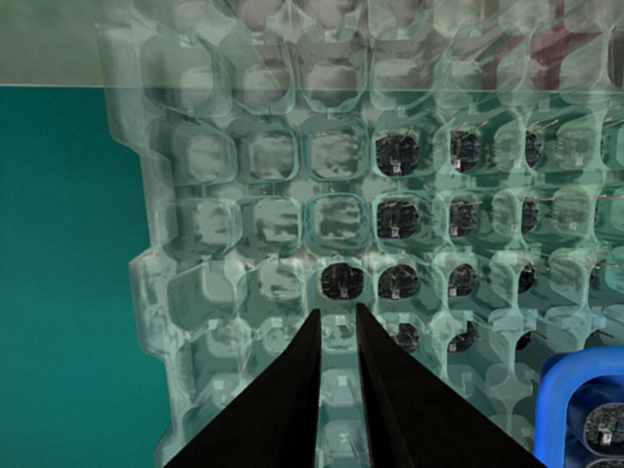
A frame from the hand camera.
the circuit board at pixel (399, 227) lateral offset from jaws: right by 1.3in
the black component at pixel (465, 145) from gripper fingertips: 4.1in
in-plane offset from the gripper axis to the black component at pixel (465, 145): right by 2.5in and up by 2.5in
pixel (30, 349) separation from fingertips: 7.1in
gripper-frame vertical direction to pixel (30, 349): down
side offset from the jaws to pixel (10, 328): left by 7.1in
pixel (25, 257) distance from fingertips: 6.8in
